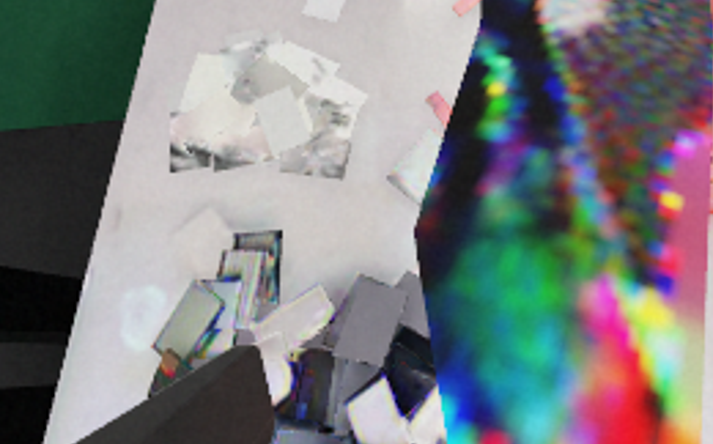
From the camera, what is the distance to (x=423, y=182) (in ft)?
0.970

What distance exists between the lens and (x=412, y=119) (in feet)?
1.001

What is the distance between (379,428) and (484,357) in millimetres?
201

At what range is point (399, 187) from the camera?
0.298m

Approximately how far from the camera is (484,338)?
0.072 metres

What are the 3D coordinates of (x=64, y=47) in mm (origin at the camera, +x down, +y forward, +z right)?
(-316, 1352, -481)

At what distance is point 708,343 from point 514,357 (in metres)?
0.225

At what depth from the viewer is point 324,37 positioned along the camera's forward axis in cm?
32.4

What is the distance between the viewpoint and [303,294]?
0.298m

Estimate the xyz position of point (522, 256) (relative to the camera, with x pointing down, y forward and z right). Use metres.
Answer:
(0.004, 0.075, 0.019)

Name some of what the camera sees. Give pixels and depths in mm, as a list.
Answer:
- off-white thin chips (223, 130): 324 mm
- grey block (377, 324): 278 mm

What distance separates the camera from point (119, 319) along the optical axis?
321 mm

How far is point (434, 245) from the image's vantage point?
0.080 m
